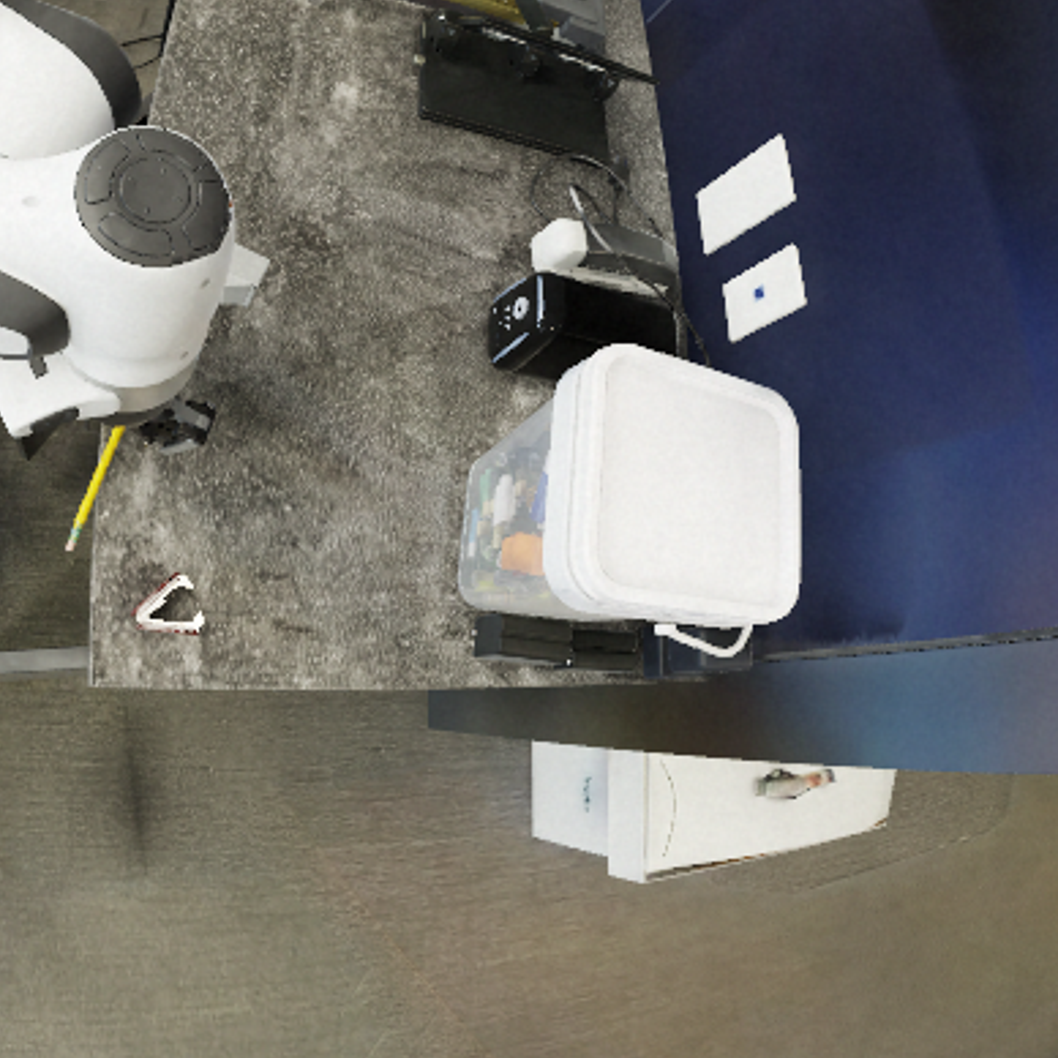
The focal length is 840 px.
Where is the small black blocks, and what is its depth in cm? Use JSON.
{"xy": [511, 631], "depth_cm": 72.0}
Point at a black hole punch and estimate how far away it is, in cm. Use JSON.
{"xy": [470, 66], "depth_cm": 84.6}
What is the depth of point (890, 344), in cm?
66.8
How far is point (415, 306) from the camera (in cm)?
79.3
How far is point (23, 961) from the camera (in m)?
1.233
